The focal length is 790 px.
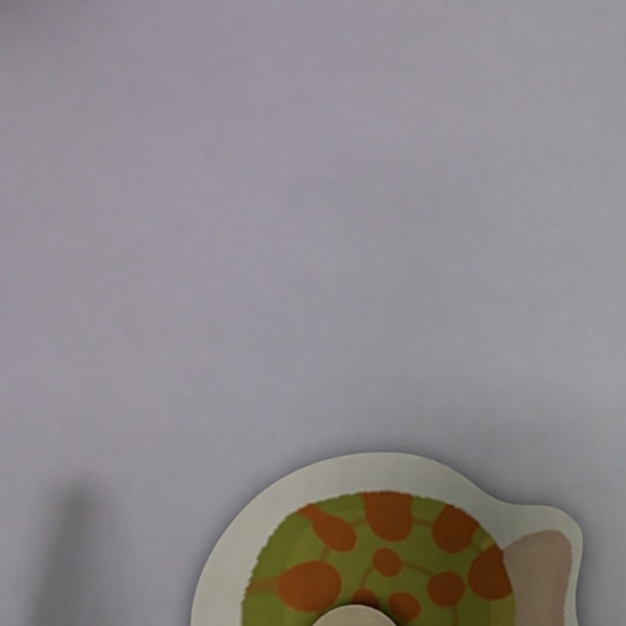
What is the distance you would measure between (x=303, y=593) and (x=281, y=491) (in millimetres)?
14

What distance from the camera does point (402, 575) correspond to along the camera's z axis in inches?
3.87

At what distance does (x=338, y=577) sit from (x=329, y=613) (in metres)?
0.01

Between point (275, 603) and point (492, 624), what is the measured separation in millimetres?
27

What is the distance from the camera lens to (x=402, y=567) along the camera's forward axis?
9.9 cm

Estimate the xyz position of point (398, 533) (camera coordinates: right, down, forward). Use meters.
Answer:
(0.011, 0.029, 0.101)

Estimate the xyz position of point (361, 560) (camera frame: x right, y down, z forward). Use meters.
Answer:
(0.006, 0.032, 0.100)

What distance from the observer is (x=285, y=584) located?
0.324 ft

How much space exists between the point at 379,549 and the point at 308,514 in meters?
0.01

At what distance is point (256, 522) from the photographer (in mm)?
103

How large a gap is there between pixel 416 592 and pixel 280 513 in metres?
0.02

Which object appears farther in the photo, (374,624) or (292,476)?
(292,476)

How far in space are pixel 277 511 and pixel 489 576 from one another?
0.094ft

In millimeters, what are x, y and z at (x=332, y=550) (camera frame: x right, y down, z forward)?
(2, 31, 100)

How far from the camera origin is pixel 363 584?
98 millimetres

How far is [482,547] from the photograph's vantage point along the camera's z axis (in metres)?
0.10

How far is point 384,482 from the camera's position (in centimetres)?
10.4

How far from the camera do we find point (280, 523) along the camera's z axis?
0.10 meters

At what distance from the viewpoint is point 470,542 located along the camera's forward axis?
3.92 inches
